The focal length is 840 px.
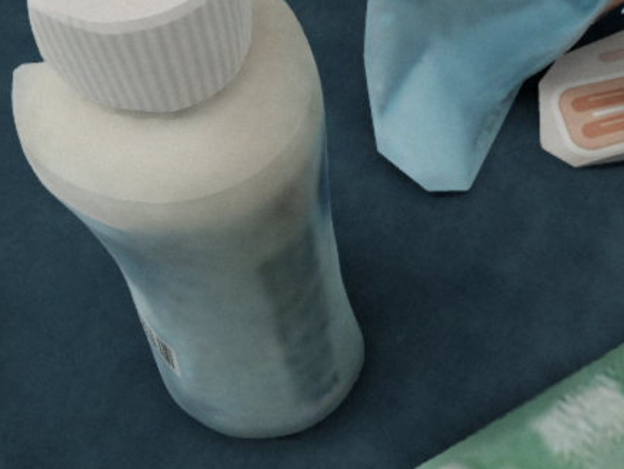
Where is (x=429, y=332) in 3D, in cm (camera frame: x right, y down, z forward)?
(3.9, 3.2, 27.6)

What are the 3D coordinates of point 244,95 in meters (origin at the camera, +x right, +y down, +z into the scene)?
(-0.013, -0.027, 0.167)

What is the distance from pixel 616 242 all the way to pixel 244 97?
0.566 ft

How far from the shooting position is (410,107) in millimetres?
305

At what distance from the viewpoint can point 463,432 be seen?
0.848 feet

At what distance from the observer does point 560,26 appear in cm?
26.9

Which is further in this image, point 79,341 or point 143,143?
point 79,341

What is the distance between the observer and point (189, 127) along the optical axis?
0.163m

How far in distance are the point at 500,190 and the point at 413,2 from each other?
74 millimetres

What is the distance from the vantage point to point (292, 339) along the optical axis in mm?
223

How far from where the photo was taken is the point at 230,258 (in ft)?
0.597

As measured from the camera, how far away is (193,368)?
0.225 meters

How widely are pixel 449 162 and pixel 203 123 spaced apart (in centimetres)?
15.6

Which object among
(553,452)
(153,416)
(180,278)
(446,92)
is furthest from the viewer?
(446,92)

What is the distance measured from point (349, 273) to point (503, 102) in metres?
0.094

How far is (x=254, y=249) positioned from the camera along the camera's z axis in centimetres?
18.3

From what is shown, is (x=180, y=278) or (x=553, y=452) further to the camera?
(x=553, y=452)

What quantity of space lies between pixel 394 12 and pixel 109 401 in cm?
16.4

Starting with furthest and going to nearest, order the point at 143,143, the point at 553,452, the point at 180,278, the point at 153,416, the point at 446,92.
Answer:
the point at 446,92 > the point at 153,416 > the point at 553,452 > the point at 180,278 > the point at 143,143

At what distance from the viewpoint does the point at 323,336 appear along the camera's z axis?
0.234m

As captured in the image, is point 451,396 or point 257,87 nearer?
point 257,87

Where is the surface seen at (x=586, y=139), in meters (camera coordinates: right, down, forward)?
(0.101, -0.035, 0.306)

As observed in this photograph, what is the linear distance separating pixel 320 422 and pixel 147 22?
159mm
